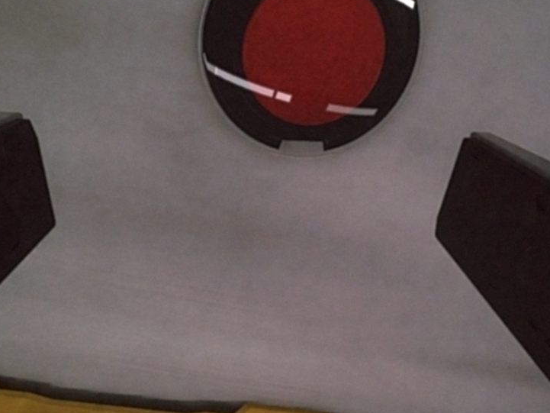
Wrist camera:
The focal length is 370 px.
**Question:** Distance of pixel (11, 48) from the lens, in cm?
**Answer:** In this image, the depth of pixel (11, 48) is roughly 11 centimetres.

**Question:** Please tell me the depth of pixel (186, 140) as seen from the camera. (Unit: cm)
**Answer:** In this image, the depth of pixel (186, 140) is roughly 12 centimetres.

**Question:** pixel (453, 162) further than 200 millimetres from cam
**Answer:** no

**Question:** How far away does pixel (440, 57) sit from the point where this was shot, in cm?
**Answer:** The distance between the lens and pixel (440, 57) is 11 centimetres.

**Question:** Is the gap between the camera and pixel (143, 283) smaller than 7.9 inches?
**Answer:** yes

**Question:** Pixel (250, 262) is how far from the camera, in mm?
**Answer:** The estimated depth of pixel (250, 262) from the camera is 155 millimetres.

